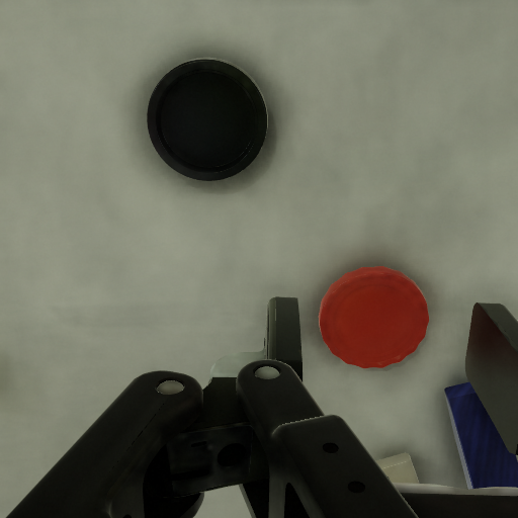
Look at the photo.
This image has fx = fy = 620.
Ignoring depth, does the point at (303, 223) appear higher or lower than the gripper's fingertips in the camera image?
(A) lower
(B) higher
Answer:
B
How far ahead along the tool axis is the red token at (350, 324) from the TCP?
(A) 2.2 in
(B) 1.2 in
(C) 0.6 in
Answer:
C
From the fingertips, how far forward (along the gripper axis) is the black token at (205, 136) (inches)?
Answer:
0.5 in
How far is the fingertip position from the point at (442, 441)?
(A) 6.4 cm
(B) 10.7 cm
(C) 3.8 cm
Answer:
A
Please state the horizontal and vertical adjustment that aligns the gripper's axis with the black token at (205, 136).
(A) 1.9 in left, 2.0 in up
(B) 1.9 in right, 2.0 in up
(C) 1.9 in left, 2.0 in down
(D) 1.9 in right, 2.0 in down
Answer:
A
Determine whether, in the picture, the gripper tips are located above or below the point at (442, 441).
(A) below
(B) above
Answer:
B
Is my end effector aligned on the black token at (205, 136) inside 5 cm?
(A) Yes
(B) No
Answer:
B
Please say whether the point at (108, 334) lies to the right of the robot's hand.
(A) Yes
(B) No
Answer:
B
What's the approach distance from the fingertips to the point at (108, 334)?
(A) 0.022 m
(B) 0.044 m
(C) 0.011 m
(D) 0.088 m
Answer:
A
